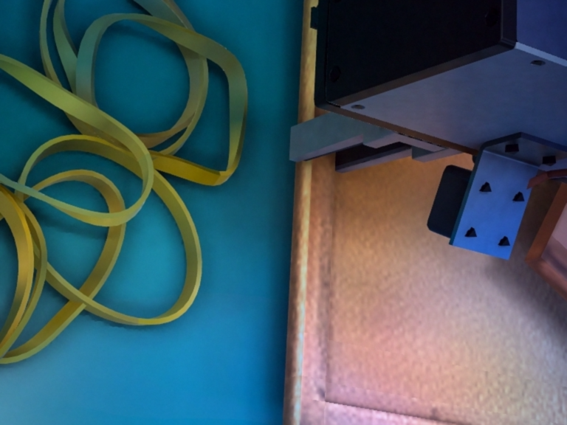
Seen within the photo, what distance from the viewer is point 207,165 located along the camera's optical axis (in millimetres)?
643

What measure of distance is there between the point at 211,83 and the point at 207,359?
0.11 metres

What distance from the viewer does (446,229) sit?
1.836 feet

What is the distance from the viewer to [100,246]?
0.61 meters

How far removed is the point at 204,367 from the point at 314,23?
0.15 m

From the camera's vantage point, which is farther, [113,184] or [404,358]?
[404,358]

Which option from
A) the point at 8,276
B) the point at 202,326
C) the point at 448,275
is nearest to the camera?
the point at 8,276

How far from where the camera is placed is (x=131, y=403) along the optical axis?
0.60 m

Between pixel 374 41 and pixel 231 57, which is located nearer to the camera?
pixel 374 41

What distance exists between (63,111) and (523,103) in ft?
0.61

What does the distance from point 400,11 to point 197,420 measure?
0.20m

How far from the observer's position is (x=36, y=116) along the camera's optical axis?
605 millimetres

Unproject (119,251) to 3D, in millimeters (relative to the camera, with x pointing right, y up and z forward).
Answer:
(-61, -15, 614)

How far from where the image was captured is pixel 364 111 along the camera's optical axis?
0.53 metres

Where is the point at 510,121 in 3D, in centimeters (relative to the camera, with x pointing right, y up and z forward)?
(7.3, 2.9, 52.9)

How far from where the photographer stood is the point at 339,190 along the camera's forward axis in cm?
64.8

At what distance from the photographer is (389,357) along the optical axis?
2.131 feet
